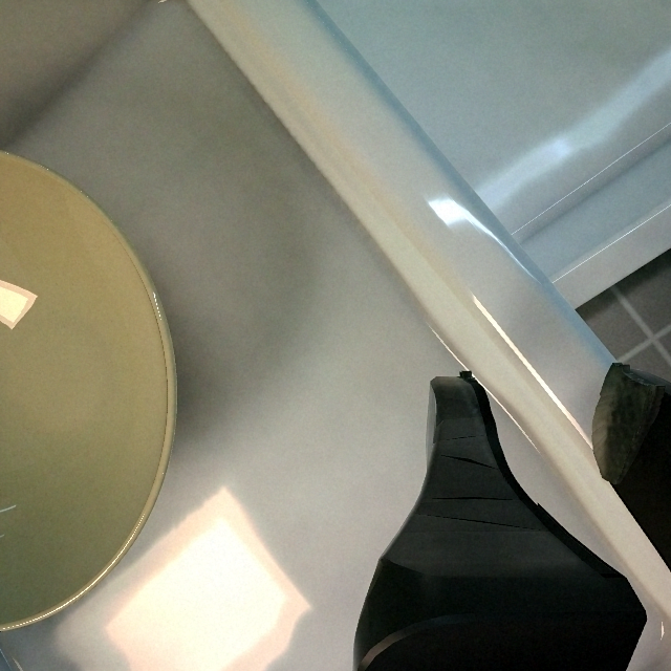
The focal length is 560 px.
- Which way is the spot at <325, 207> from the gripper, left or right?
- left
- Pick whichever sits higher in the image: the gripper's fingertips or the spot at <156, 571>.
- the gripper's fingertips
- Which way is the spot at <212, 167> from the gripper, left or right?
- left
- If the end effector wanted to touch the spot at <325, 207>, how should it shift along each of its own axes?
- 44 mm left; 12 mm down; 201 mm forward
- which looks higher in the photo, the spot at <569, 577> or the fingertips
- the fingertips
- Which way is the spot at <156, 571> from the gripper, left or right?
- left
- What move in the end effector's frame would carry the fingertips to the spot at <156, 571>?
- 146 mm left; 206 mm down; 123 mm forward
